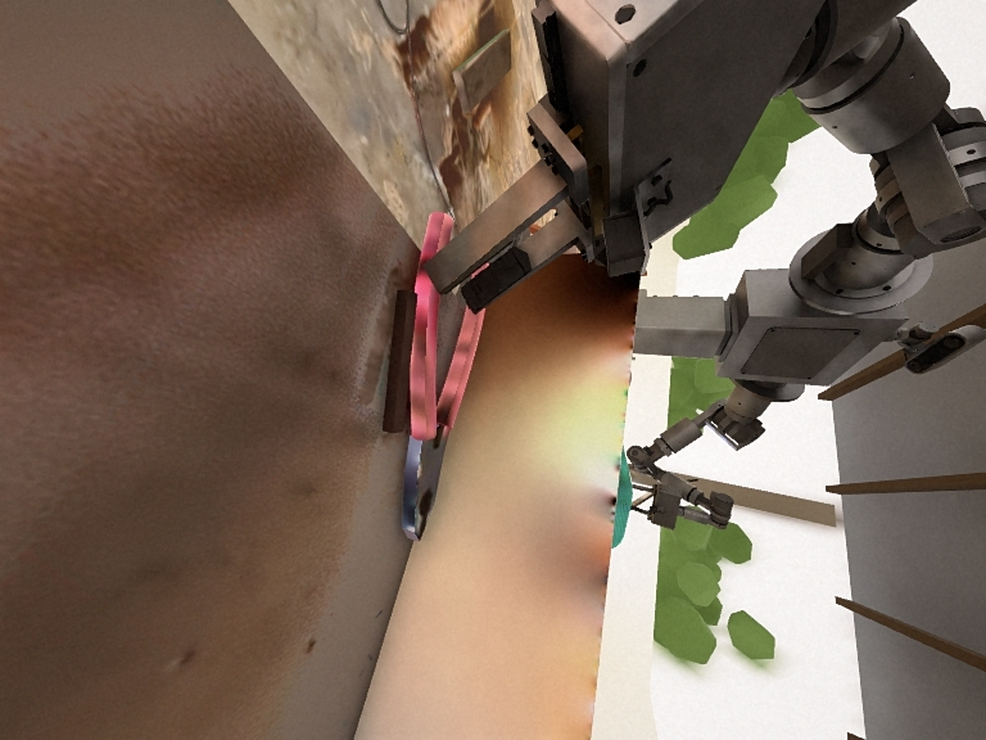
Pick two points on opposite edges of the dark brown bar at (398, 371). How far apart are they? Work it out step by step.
True size ≈ 8.1 cm
Edges: (392, 432), (407, 290)
Size in pixels = sqrt((407 - 392)^2 + (432 - 290)^2) = 143 px
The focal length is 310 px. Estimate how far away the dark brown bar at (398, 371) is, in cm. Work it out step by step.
Distance = focal length * true size / size in pixels = 310 * 8.1 / 143 = 17.6 cm
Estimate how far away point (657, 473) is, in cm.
136.5
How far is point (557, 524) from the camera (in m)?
0.193
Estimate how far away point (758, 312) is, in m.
0.805
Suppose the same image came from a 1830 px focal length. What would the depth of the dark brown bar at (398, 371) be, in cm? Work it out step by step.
Distance = focal length * true size / size in pixels = 1830 * 8.1 / 143 = 103.7 cm
